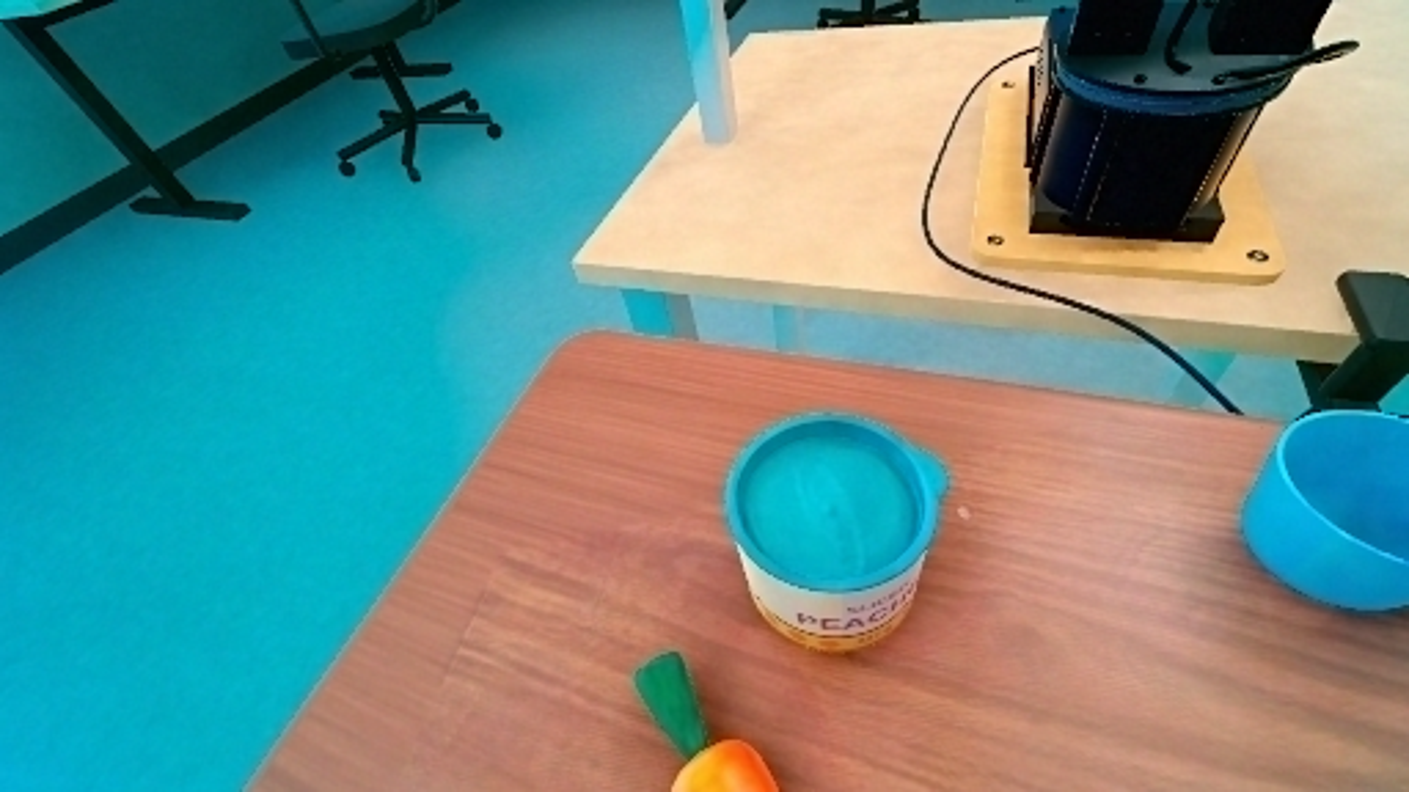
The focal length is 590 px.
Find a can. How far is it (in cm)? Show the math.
Position in the image: (829, 614)
Edge pixels: (754, 597), (910, 602)
Size in the image = sqrt((910 - 754)**2 + (602 - 597)**2) = 156 px
Actual size ~ 5.0 cm
Distance from the camera = focal length * actual size / size in the image = 590 * 5.0 / 156 = 18.9 cm
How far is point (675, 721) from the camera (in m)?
0.177
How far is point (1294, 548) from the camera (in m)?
0.179
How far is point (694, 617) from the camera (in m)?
0.220
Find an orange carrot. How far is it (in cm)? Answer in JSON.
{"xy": [678, 708], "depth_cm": 17.9}
